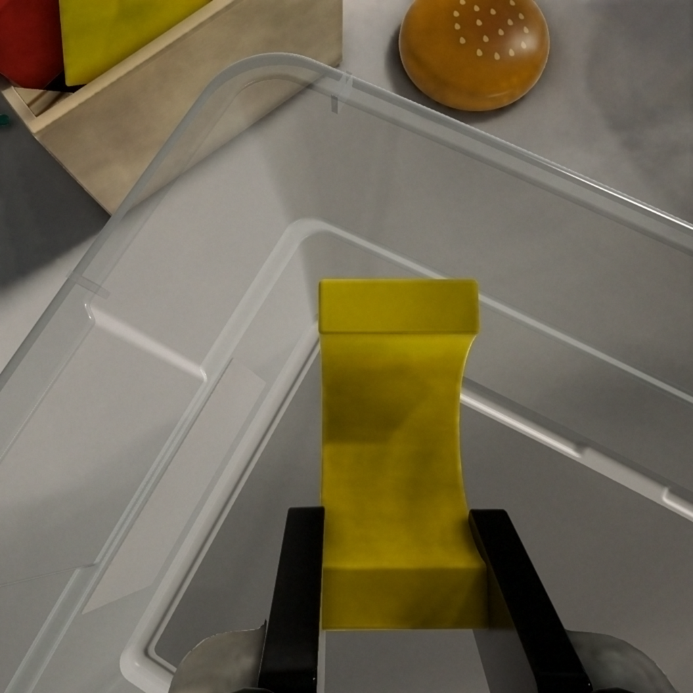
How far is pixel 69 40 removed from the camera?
148 millimetres

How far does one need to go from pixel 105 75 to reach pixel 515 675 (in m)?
0.196

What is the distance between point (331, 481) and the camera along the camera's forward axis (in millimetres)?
102

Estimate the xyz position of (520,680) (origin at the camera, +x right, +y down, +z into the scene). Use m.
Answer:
(0.024, 0.045, 0.066)

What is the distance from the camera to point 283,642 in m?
0.065

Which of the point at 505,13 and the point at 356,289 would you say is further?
the point at 505,13

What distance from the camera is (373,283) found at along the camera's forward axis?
0.295 ft

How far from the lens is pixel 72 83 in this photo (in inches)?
6.28

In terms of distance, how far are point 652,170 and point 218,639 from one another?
25.7 cm

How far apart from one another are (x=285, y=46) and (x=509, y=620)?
0.711 ft

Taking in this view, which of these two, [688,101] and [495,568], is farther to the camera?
[688,101]

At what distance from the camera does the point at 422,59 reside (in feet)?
0.733

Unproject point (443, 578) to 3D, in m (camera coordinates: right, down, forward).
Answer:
(0.016, 0.039, 0.082)

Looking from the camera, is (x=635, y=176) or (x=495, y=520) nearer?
(x=495, y=520)

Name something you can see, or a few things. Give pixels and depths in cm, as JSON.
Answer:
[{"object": "yellow arch block", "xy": [396, 405], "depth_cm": 10.4}]

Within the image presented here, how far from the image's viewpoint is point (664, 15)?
24.5cm

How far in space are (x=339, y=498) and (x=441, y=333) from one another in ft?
0.130

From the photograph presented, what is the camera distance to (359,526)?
0.094 m
